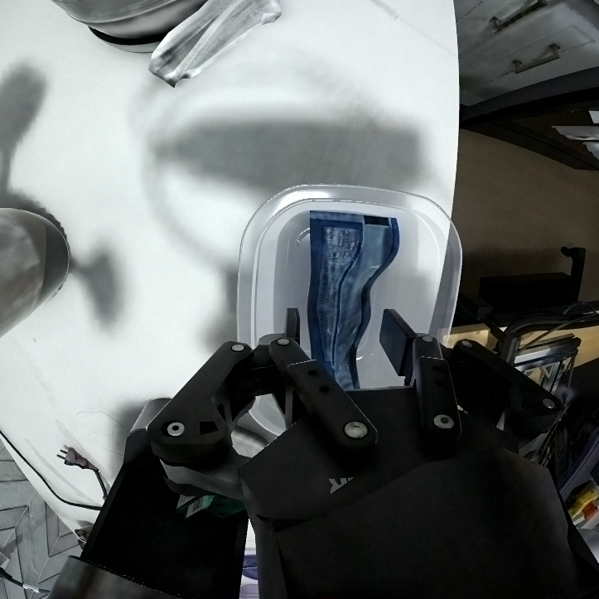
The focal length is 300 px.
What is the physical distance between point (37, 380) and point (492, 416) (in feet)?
1.38

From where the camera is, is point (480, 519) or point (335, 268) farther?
point (335, 268)

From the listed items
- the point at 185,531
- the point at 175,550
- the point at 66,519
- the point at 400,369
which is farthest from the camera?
the point at 66,519

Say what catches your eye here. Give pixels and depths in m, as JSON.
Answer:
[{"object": "clear bag", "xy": [185, 53], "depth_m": 0.137}, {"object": "blue wavy strip", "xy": [347, 304], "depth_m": 0.184}]

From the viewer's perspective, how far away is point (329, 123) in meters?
0.17

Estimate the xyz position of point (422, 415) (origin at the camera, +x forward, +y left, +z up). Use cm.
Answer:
(7.6, -3.5, -3.3)

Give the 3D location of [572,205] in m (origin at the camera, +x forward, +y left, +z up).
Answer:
(1.042, -1.415, 0.476)

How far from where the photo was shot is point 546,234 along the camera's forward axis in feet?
3.62

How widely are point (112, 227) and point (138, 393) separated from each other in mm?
157

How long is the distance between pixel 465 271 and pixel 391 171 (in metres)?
1.18

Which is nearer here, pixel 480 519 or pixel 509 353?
pixel 480 519

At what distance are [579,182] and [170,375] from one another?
1.88 m

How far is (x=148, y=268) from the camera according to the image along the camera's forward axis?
20.7cm

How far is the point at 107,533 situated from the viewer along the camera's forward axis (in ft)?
0.56

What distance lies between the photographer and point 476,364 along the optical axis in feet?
0.36

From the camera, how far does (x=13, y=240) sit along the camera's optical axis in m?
0.13

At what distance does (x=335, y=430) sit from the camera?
70 millimetres

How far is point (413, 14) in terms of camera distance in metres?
0.14
